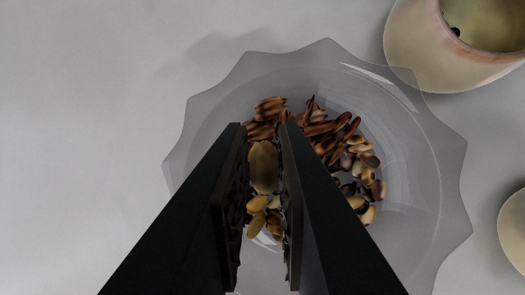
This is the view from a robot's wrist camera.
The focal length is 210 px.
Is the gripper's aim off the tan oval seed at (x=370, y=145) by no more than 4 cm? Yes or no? No
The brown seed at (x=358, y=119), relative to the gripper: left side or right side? Right
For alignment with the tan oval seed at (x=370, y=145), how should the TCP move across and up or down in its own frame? Right 7.5 cm, down 2.3 cm
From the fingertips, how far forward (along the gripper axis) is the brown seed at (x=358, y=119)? Roughly 7.2 cm
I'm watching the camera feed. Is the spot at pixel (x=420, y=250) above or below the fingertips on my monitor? Below
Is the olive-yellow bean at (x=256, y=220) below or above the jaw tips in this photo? Below
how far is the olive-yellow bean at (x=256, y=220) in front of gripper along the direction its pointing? Roughly 5.6 cm
